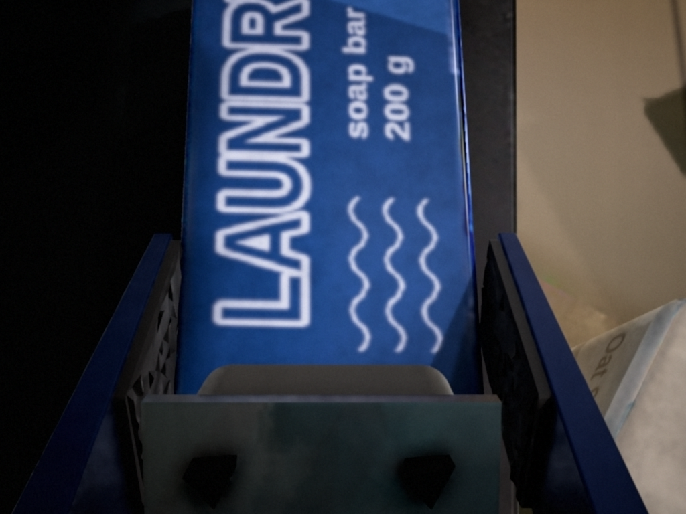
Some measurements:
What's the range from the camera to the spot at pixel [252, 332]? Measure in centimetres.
16.2cm
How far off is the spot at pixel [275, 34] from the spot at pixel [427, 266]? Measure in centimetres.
6.3cm
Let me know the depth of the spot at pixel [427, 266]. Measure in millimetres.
167mm
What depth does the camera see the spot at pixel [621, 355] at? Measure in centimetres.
21.5cm
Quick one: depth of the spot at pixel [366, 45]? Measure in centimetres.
18.2cm
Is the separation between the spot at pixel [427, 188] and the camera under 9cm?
No
